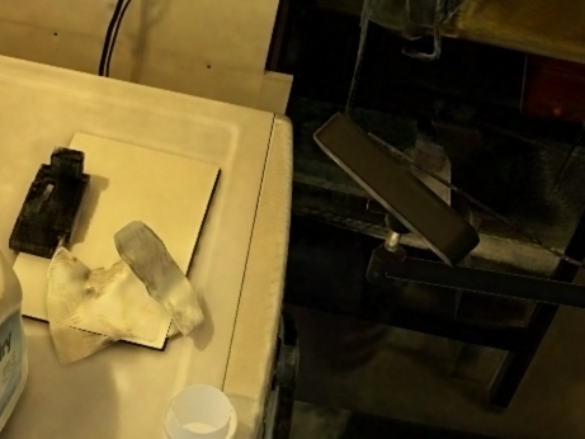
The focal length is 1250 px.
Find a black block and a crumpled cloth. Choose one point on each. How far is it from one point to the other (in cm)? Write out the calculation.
Black block: pixel (47, 207), depth: about 140.5 cm
Crumpled cloth: pixel (133, 282), depth: about 137.6 cm
Gap in the image plane: about 12.9 cm
Depth gap = 140.5 - 137.6 = 2.9 cm
Distance = sqrt(gap in the image plane^2 + depth gap^2) = sqrt(12.9^2 + 2.9^2) = 13.2 cm
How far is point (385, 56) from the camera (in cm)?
204.3
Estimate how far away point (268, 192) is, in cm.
152.7
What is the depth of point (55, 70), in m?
1.62
